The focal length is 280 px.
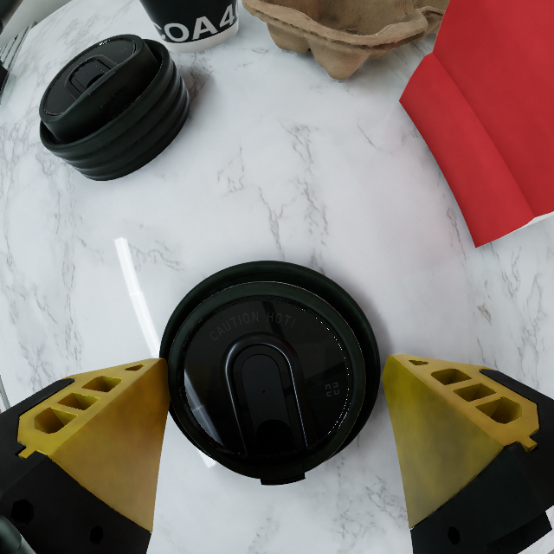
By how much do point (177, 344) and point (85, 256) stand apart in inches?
3.63

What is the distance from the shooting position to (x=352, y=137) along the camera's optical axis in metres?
0.139

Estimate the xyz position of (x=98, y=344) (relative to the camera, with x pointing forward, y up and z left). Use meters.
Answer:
(0.124, -0.036, 0.096)

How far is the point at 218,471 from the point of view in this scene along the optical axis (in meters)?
0.113

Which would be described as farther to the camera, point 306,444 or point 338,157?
point 338,157

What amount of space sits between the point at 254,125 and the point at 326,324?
0.388 ft

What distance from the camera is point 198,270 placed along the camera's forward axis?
0.129 meters

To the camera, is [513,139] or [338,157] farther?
[338,157]

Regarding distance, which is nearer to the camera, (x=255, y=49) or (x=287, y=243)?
(x=287, y=243)

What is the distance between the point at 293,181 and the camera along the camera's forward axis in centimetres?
13.5

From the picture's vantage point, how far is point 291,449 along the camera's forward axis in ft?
0.277

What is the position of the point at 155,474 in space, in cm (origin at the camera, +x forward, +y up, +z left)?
(7.0, -6.7, 4.1)

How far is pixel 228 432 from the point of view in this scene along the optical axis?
0.283 ft

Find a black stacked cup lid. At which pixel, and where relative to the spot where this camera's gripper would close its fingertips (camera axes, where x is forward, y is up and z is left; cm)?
[106, 177], offset (3.6, 9.1, 10.0)

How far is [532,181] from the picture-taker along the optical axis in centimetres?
7.4

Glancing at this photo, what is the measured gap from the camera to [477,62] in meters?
0.070

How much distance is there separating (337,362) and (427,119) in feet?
0.464

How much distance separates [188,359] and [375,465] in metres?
0.108
